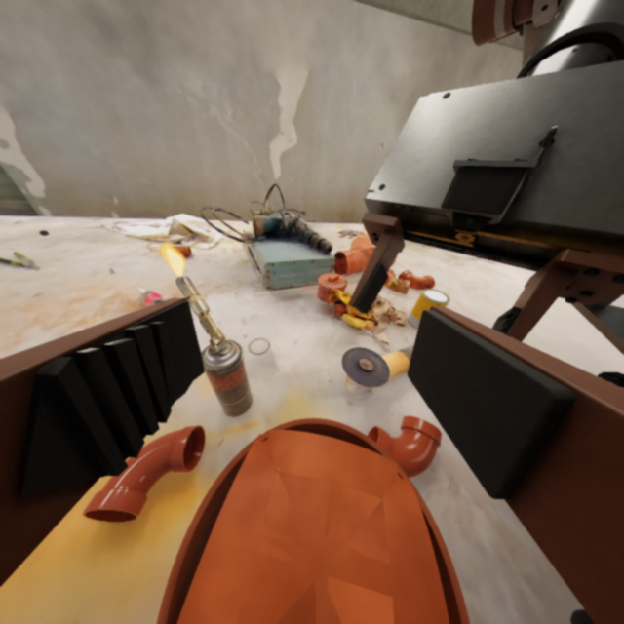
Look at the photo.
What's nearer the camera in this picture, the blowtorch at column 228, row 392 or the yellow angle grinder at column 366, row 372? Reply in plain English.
Should be the blowtorch.
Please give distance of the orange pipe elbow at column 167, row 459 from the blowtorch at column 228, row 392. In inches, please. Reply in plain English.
Straight line: 4.9 in.
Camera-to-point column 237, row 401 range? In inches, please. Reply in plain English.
Roughly 14.6 in from the viewpoint.
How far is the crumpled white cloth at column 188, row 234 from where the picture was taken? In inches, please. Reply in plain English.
Somewhere near 43.5 in.
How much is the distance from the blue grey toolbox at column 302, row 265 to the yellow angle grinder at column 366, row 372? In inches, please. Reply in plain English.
20.0 in or so.
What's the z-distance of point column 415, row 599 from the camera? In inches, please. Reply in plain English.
I'd say 2.5 in.
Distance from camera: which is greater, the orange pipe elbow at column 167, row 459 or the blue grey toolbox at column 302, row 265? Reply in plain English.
My answer is the blue grey toolbox.
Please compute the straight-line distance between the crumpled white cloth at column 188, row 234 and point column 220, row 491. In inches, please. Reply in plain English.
Somewhere around 52.3 in.
